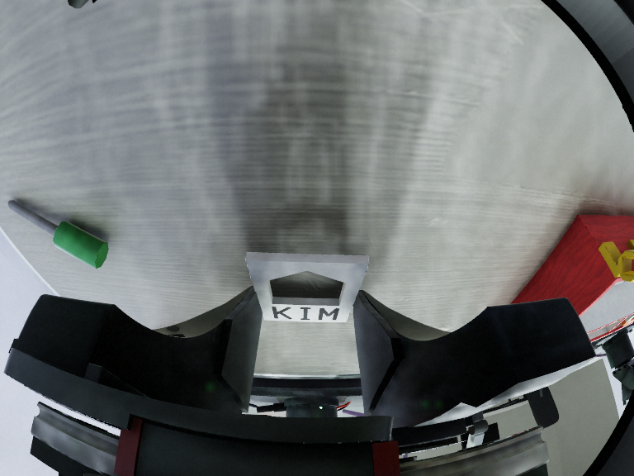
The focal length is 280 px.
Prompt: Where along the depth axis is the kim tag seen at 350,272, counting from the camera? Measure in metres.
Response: 0.113

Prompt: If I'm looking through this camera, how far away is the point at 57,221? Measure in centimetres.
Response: 10.9

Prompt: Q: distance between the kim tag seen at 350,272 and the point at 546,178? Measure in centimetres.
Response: 9.9

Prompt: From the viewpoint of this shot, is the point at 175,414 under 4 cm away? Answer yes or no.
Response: Yes.

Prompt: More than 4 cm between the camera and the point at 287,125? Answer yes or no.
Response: Yes.

